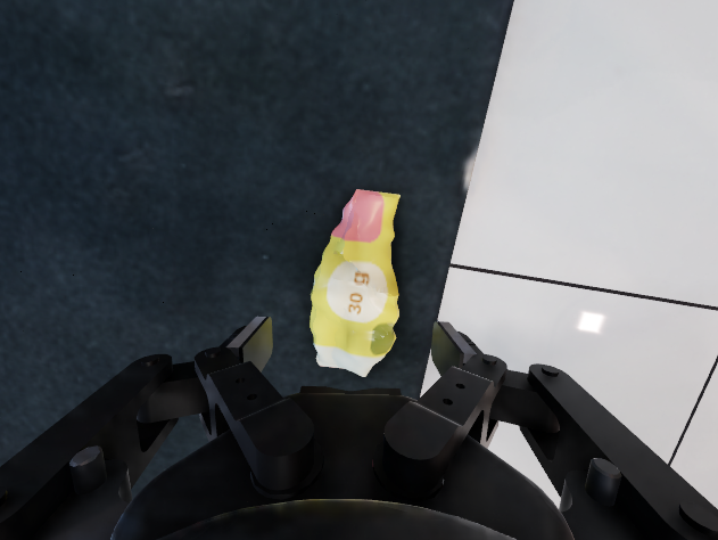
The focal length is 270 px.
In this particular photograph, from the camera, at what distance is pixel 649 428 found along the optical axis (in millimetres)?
237

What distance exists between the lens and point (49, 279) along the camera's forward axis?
203 mm

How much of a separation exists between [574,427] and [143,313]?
261mm

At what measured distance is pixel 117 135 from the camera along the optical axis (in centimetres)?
18.5

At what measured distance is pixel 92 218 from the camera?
195 millimetres

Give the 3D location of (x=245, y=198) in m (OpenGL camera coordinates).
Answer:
(-0.081, 0.051, -0.194)

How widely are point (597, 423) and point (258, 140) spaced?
215mm

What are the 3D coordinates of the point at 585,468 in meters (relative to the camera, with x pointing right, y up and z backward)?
(0.056, -0.049, -0.068)

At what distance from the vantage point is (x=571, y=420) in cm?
7.4

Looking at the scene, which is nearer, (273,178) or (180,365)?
(180,365)

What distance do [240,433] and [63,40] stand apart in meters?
0.269

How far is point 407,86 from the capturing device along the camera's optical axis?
0.593 ft

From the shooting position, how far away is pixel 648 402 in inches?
9.13

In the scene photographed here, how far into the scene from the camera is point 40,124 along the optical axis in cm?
18.3

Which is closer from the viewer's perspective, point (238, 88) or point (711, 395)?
point (238, 88)

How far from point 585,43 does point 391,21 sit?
127mm

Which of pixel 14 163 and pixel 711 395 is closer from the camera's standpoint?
pixel 14 163
